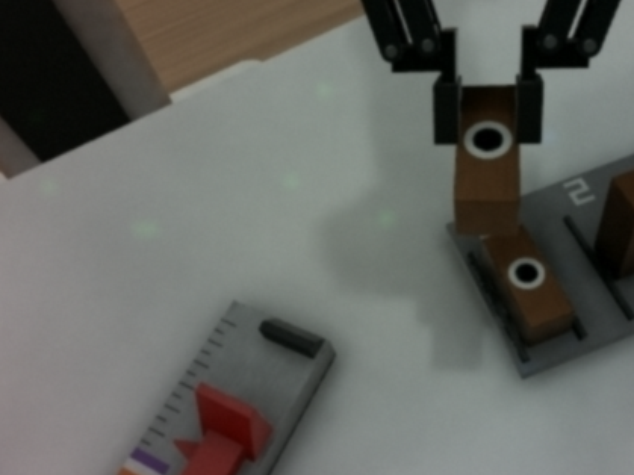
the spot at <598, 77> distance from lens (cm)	32.6
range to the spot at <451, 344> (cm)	26.4
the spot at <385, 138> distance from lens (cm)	33.4
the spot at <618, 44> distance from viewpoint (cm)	33.6
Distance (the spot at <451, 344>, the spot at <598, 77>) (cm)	16.9
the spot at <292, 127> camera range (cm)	35.2
